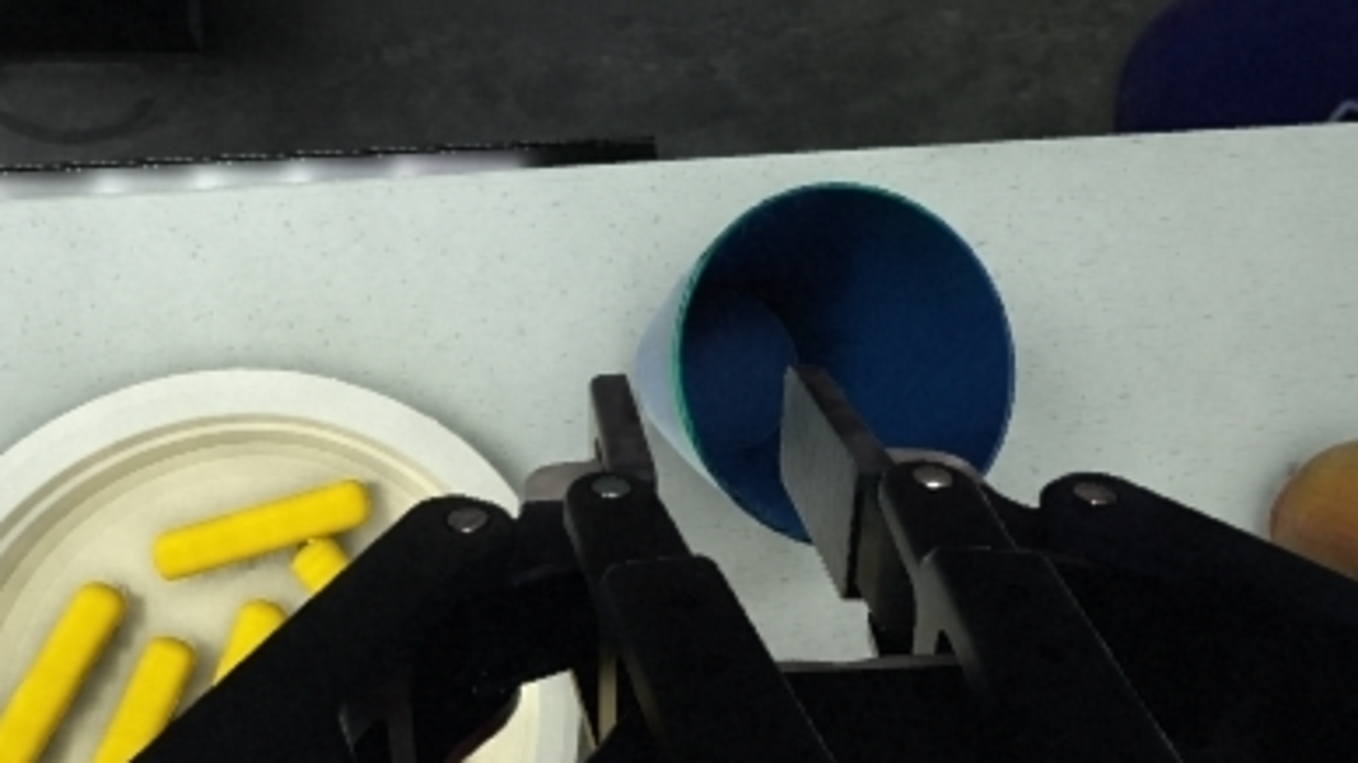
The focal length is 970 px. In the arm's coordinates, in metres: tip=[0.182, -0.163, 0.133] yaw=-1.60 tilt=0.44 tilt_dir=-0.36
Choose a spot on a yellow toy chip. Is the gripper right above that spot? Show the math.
Yellow toy chip: at (5, 743)
Going straight down, the gripper lands at: (576, 409)
Error right in the picture ≈ -0.146 m
Error up in the picture ≈ -0.076 m
Picture right, in the arm's axes = (cos(yaw), sin(yaw)) = (cos(-1.60), sin(-1.60)) = (-0.029, -1.000)
Picture up, in the arm's axes = (-sin(yaw), cos(yaw)) = (1.000, -0.029)
Move = error right · picture right + error up · picture up = -0.146 · (-0.029, -1.000) + (-0.076) · (1.000, -0.029) = (-0.072, 0.148) m
New position = tip + move = (0.182, -0.163) + (-0.072, 0.148) = (0.110, -0.015) m
Length of the move = √((-0.072)² + 0.148²) = 0.165 m
Lined up (within 0.02 m)? 0.165 ≥ 0.02, so no
